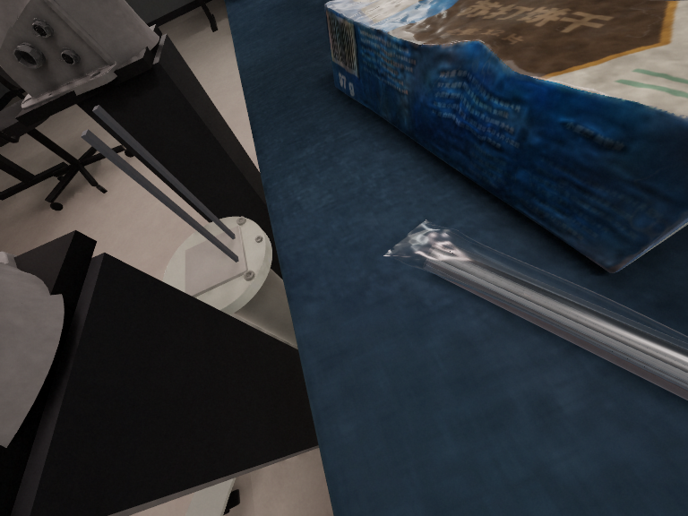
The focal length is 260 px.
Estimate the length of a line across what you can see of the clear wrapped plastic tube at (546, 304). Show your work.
Real span ≈ 1.7 cm
Edges: (537, 325), (559, 276)
Apparent span = √((559 − 537)² + (325 − 276)²) = 54 px
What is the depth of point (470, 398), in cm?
8.1
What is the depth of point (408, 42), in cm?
11.0
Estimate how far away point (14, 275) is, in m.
0.14
